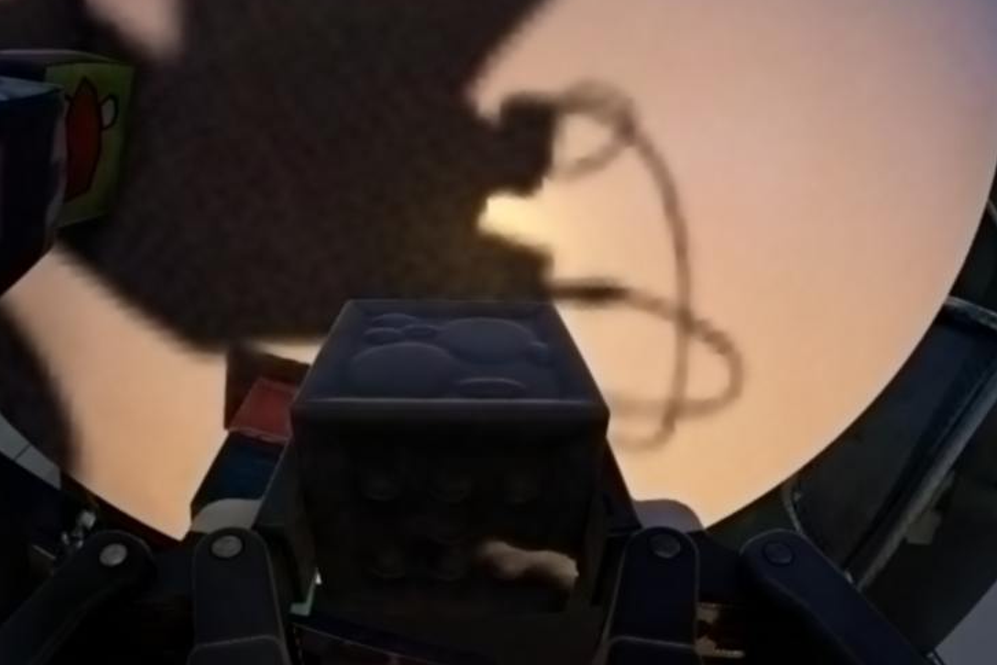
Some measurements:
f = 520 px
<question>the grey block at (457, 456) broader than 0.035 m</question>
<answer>yep</answer>
